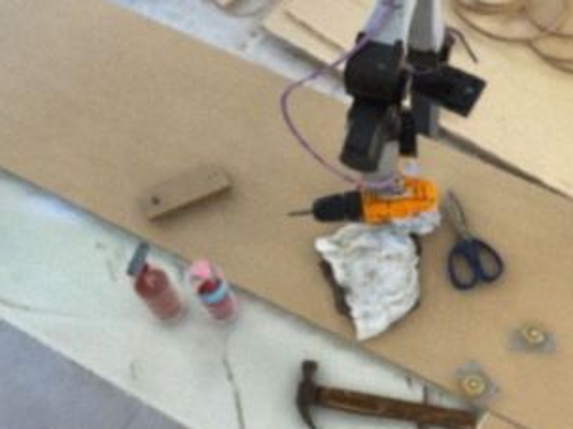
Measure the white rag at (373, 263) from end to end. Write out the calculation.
Real size: about 17.8 cm
Endpoints: (355, 223), (399, 318)
Size in pixels = sqrt((399 - 355)^2 + (318 - 223)^2) = 105 px
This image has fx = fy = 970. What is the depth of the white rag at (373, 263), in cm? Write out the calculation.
Depth = focal length * real size / size in pixels = 970 * 17.8 / 105 = 164.4 cm
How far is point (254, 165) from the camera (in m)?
1.712
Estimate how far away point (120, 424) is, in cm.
229.8
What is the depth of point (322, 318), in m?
1.586
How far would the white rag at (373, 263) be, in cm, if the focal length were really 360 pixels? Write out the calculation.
Depth = focal length * real size / size in pixels = 360 * 17.8 / 105 = 61.0 cm
